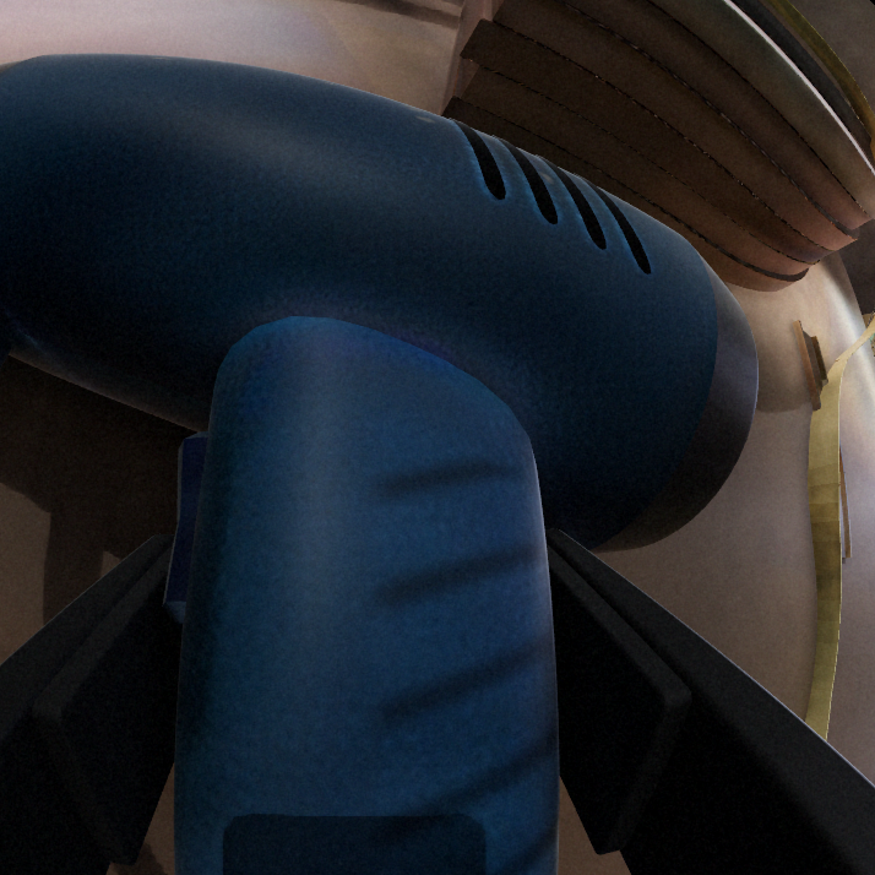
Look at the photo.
To aim the arm at the rounded shelf board at <599, 150>, jog it 4 inches to the right and 5 inches up.
The camera sees the edge banding strip at <822, 525> at a depth of 8 inches.
The left/right gap between the gripper fingers and the edge banding strip at <822, 525> measures 10 inches to the right.
The axial distance from the jaws to the rounded shelf board at <599, 150> is 4 inches.
